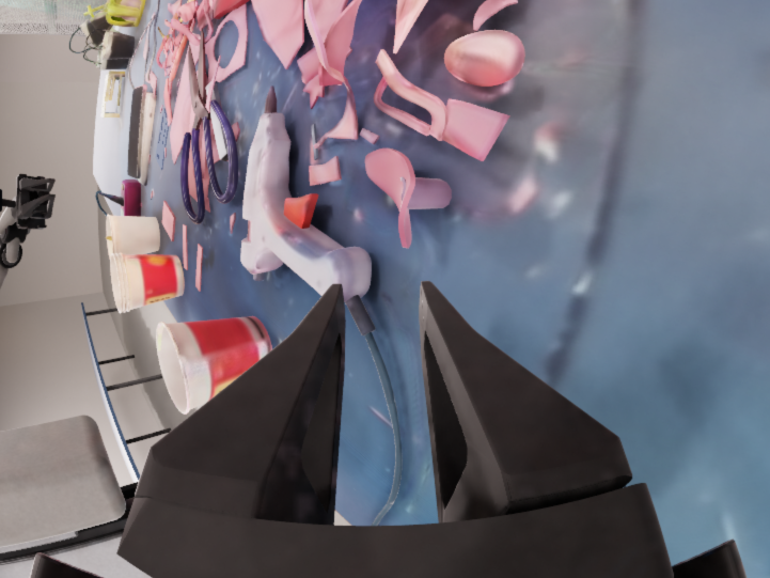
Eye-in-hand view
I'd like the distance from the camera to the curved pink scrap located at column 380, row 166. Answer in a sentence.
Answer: The distance between the lens and the curved pink scrap located at column 380, row 166 is 17.4cm.
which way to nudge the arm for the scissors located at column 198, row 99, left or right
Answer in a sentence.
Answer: The side of the gripper that the scissors located at column 198, row 99 is on is the left.
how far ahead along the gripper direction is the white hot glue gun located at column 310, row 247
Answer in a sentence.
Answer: Along where the gripper points, the separation between its tips and the white hot glue gun located at column 310, row 247 is 8.3cm.
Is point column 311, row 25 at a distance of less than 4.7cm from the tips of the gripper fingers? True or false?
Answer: False
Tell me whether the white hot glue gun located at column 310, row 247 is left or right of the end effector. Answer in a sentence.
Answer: With respect to the fingers, the white hot glue gun located at column 310, row 247 is located on the left.
